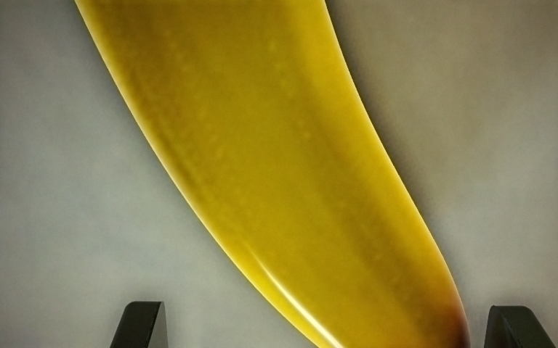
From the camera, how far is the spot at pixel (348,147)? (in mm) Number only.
90
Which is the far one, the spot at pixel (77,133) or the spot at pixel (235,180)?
spot at pixel (77,133)
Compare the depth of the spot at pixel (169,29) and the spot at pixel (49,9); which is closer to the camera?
spot at pixel (169,29)
